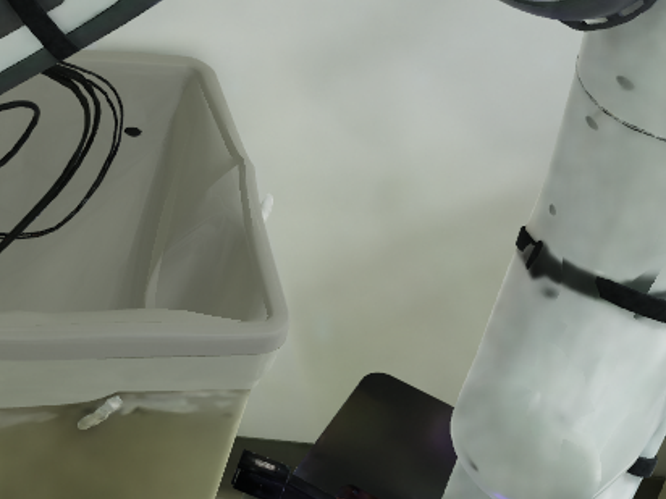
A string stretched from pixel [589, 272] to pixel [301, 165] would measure 4 ft.
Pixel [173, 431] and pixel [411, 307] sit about 2 ft from each other.
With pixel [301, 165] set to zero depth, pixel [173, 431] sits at -1 ft.
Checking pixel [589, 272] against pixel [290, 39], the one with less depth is pixel [589, 272].
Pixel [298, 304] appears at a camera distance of 8 ft.
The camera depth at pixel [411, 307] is 8 ft.
